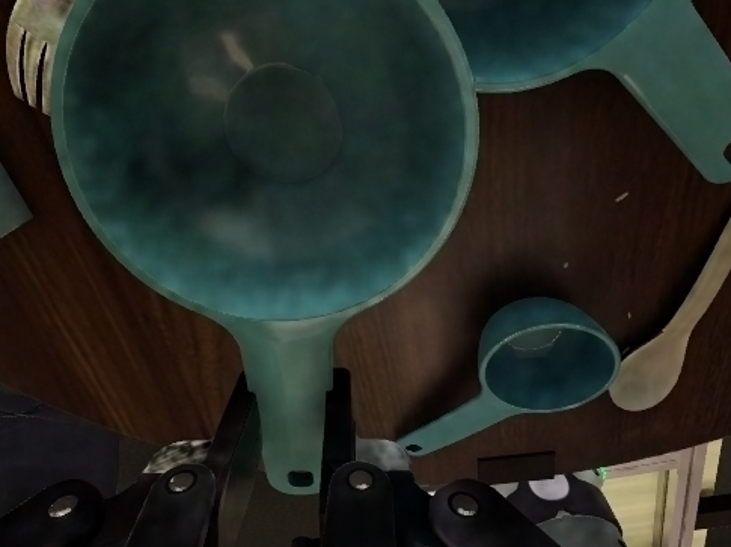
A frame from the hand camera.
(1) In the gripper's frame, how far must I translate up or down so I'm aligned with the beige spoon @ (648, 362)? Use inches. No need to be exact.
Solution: 2 inches down.
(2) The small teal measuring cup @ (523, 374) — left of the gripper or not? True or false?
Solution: False.
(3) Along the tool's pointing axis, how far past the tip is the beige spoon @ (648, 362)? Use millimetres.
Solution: 100 millimetres.
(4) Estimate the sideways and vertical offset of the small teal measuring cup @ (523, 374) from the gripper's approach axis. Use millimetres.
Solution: 112 millimetres right, 49 millimetres down.
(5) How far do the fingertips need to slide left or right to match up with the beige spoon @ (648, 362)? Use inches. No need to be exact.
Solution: 7 inches right.
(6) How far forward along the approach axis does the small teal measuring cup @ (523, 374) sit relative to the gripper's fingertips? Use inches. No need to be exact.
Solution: 4 inches.
